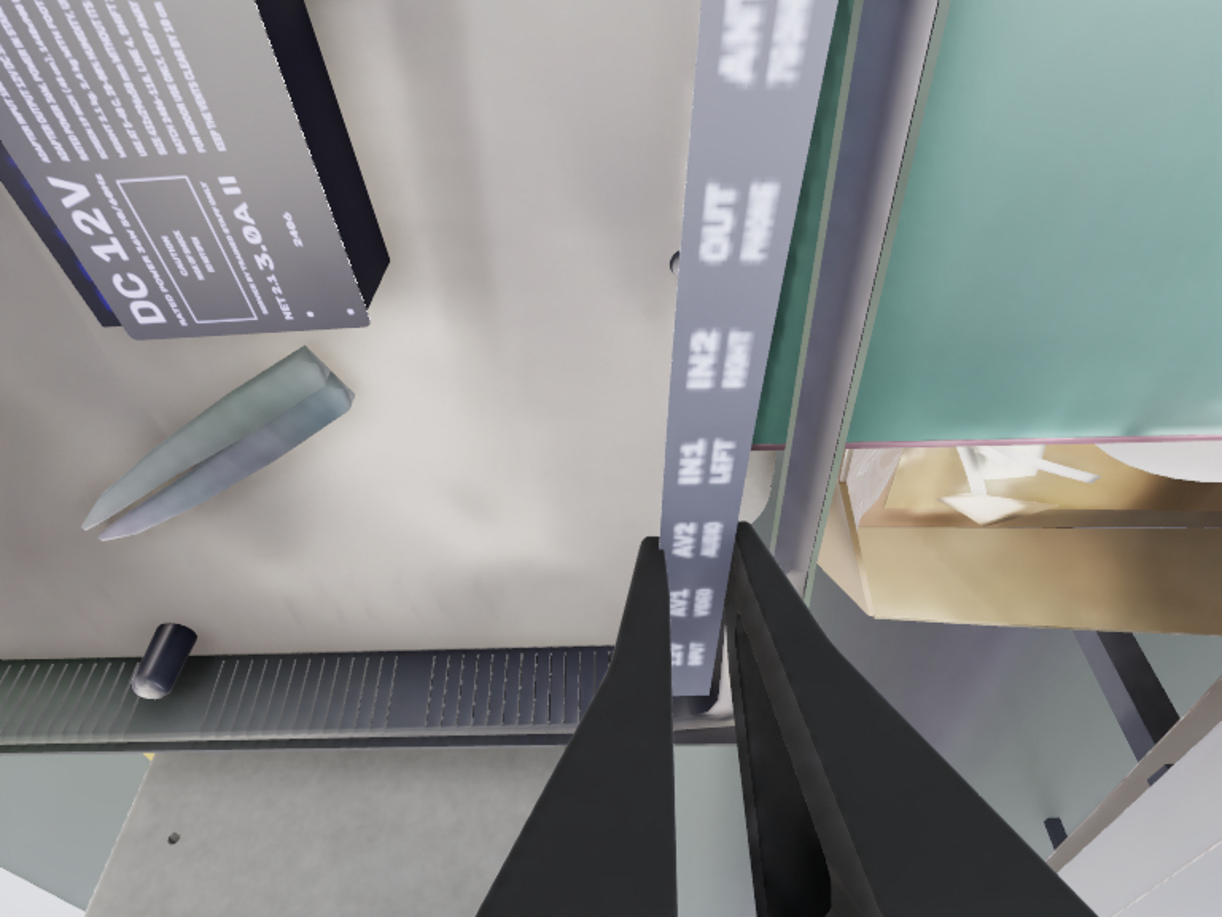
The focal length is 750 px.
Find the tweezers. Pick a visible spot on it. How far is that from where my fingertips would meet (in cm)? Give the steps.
Where the fingertips would meet: pixel (693, 551), depth ~ 13.1 cm
Tweezers: pixel (244, 443), depth ~ 19.0 cm
Ahead = object depth - fingertip depth = 19.0 - 13.1 = 5.9 cm
Right of the fingertips ~ -10.7 cm
Down from the fingertips ~ -2.0 cm
Straight-line distance = sqrt(ahead**2 + right**2 + down**2) = sqrt(5.9**2 + (-10.7)**2 + (-2.0)**2) = 12.4 cm
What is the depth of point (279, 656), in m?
0.27
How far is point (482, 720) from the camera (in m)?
0.26
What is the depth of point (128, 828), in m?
0.26
